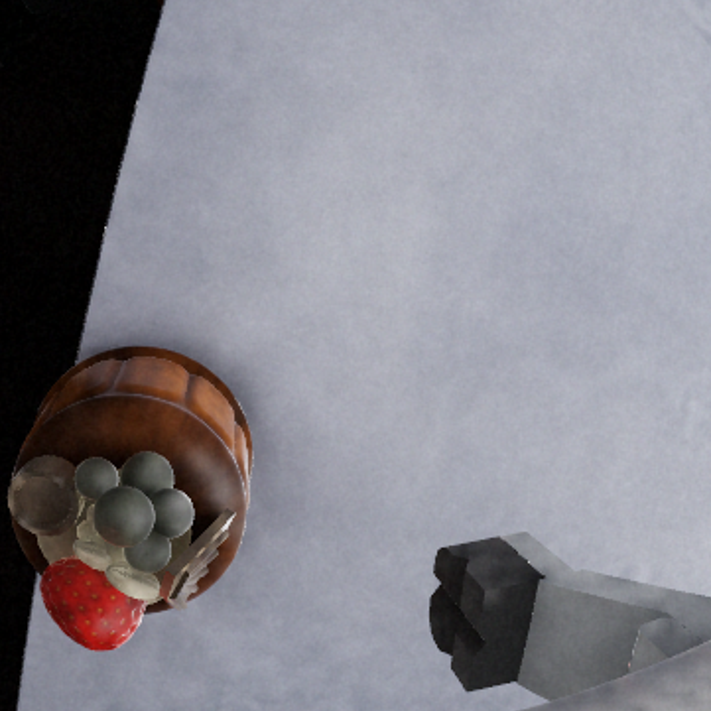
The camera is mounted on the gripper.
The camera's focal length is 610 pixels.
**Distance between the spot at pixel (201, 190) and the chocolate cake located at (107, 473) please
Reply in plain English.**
Somewhere around 8.5 cm.

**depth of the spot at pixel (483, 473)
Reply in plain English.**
The spot at pixel (483, 473) sits about 18.7 cm away.

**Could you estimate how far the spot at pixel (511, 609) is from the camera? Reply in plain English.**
Roughly 7.8 cm from the viewpoint.

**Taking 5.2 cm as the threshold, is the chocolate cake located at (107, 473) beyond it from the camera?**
Yes.

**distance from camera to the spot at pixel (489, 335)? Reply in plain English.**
About 18.0 cm.

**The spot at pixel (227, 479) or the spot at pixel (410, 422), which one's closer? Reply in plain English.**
I'd say the spot at pixel (227, 479).

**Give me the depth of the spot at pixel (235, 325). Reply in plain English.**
The depth is 16.0 cm.

